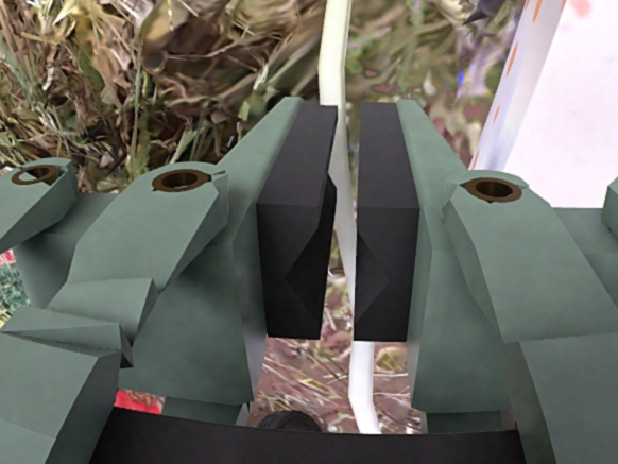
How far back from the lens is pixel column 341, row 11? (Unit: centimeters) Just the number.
8.8
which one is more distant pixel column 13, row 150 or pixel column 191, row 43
pixel column 13, row 150
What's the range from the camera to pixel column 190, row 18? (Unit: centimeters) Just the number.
36.4
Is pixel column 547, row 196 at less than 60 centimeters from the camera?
Yes.
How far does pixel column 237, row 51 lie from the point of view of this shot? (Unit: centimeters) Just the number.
39.4
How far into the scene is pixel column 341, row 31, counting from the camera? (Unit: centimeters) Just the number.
9.0
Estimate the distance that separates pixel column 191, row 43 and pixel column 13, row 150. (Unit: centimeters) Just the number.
28.2
